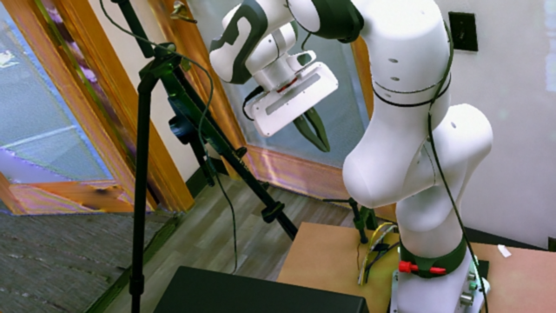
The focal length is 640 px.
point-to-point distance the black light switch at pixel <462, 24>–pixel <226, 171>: 60.2 inches.
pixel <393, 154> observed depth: 37.6 inches.
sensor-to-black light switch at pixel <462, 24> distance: 63.8 inches.
